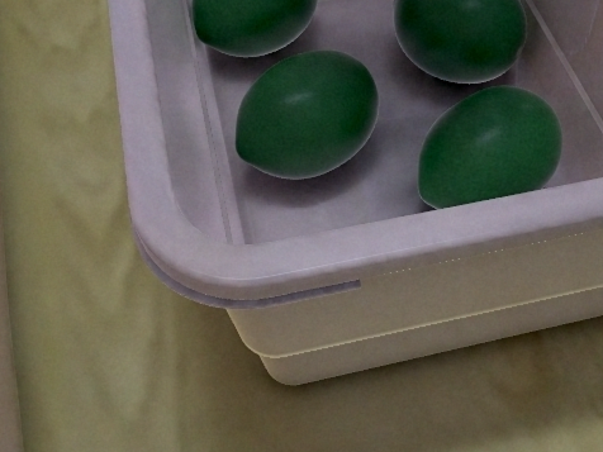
> Estimate how far from the lens the spot at pixel (398, 301) is.
[A] 8.6 inches [B] 12.3 inches
A
> How far off is the spot at pixel (212, 3) from the green lime near (322, 86)?
[A] 0.9 inches [B] 3.5 inches [C] 6.8 inches [D] 1.8 inches
B
> Of the spot at pixel (274, 337) and the spot at pixel (522, 353), which one is farther from the camera?
[A] the spot at pixel (274, 337) [B] the spot at pixel (522, 353)
B
> Roughly how much farther back than the spot at pixel (321, 80) is the spot at pixel (212, 3)?
[A] 5.9 inches [B] 10.6 inches [C] 3.2 inches [D] 1.8 inches
D
> Depth check: is the green lime near (322, 86) in front of the spot at pixel (492, 228) from the camera's point of view?
[A] Yes [B] No
B
> How far are the spot at pixel (398, 301) and the spot at pixel (274, 337) from each other?
[A] 3.5 inches [B] 1.7 inches
B
> What depth does the camera see the spot at pixel (0, 139) at?
[A] 9.6 inches [B] 14.3 inches
B
> Say how far the spot at pixel (492, 228) is from the spot at pixel (0, 139).
[A] 11.5 inches [B] 7.7 inches
A
